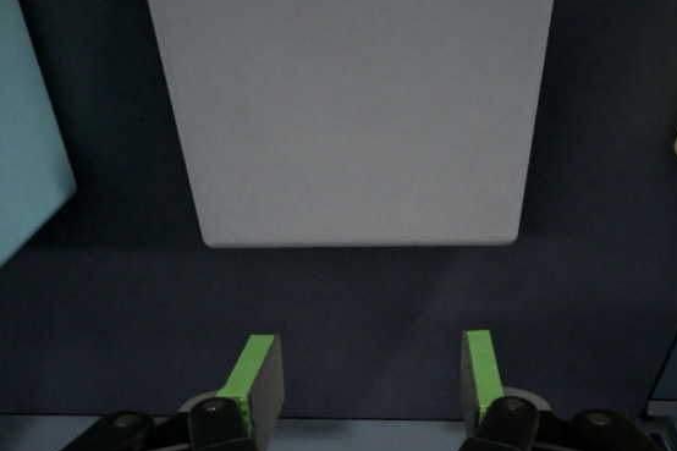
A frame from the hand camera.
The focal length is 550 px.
Is the gripper to the left of the surface at (237, 314) in the image?
A: Yes B: No
B
Which way to the surface at (166, 192) from the tool tip, left or right?
A: left B: right
A
Point the gripper at the surface at (166, 192): going by the camera picture, up or down?
A: down B: up
B
Forward gap along the tool axis between gripper tips and the surface at (166, 192)?
A: 0.033 metres B: 0.005 metres C: 0.009 metres D: 0.018 metres
A
What's the forward offset of the surface at (237, 314) from the fingertips along the tool axis?
A: 0.110 metres B: 0.051 metres C: 0.024 metres D: 0.233 metres
B
